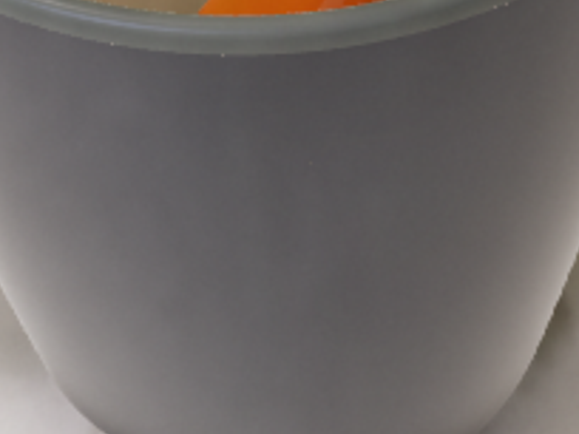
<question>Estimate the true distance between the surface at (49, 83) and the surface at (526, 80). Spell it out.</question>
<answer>Forty-four millimetres</answer>
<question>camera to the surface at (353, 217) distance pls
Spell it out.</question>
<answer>Three hundred fifty-seven millimetres</answer>
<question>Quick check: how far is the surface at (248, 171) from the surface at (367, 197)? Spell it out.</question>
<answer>Thirteen millimetres</answer>
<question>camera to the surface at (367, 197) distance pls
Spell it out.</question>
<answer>Three hundred fifty-five millimetres</answer>
